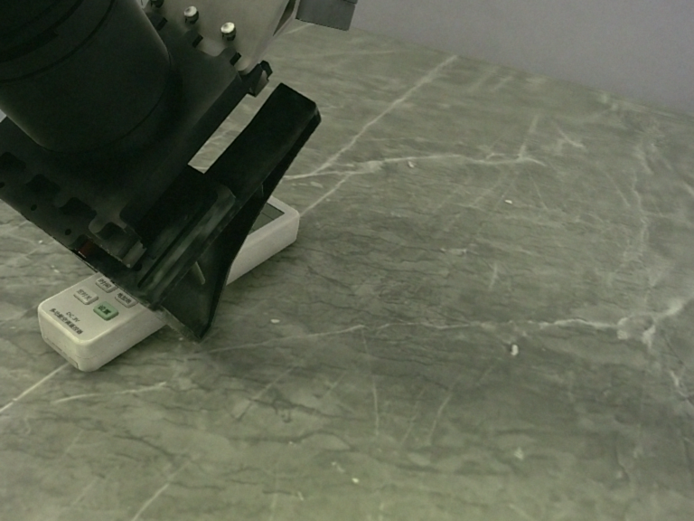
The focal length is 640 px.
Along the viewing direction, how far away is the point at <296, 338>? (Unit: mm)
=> Around 326 millimetres.
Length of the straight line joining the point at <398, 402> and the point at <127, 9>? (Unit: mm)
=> 202 millimetres
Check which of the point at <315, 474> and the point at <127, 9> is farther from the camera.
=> The point at <315, 474> is more distant.
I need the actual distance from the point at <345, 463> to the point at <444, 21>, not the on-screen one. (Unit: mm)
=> They're about 534 millimetres apart.
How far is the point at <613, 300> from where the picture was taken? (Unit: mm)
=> The camera is 398 millimetres from the point at <613, 300>.
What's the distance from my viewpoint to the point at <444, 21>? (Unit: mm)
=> I'd say 676 millimetres.
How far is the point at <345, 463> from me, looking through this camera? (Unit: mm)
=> 275 millimetres, roughly.
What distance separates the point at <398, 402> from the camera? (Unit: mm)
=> That's 305 millimetres.
